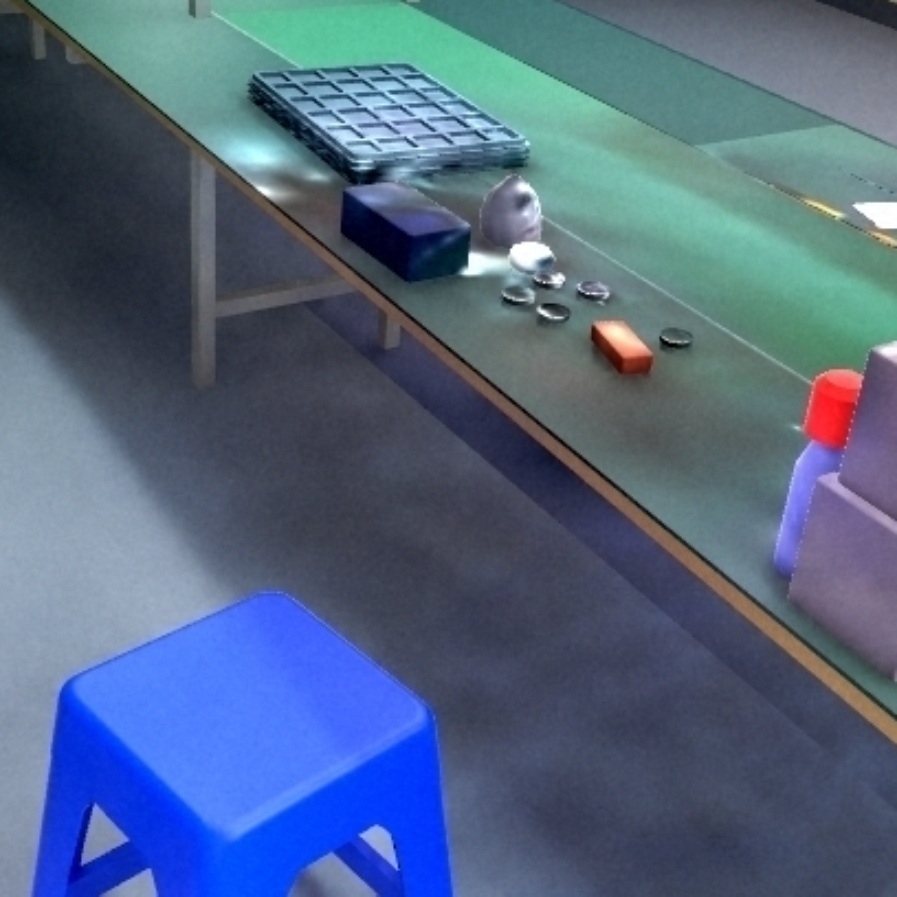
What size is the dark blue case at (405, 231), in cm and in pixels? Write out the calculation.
True size ≈ 18.1 cm
Endpoints: (343, 191), (465, 271)
Apparent size = √((465 − 343)² + (271 − 191)²) = 146 px
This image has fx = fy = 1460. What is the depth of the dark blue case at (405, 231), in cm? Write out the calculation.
Distance from the camera = focal length × true size ÷ apparent size = 1460 × 18.1 ÷ 146 = 181.0 cm
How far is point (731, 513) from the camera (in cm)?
131.4
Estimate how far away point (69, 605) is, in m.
2.291
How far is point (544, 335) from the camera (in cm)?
159.4
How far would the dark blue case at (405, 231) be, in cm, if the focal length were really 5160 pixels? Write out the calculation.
Distance from the camera = focal length × true size ÷ apparent size = 5160 × 18.1 ÷ 146 = 639.7 cm
